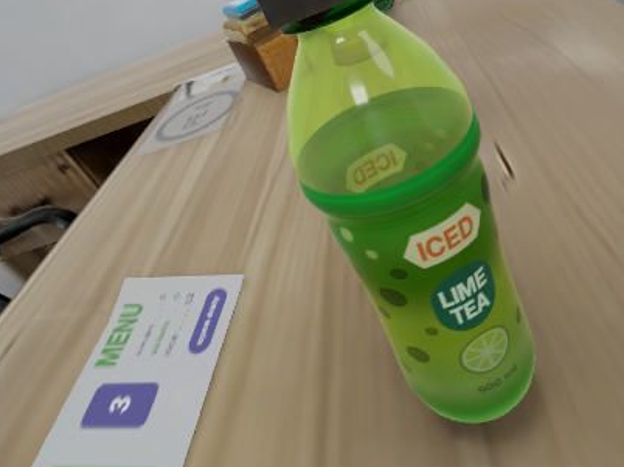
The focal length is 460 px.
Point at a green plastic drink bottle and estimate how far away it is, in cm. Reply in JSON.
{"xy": [424, 165], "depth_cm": 13.3}
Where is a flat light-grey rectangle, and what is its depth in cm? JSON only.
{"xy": [194, 109], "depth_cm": 83.4}
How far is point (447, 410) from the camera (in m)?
0.20
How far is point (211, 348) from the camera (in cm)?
34.8
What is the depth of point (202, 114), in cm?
79.7
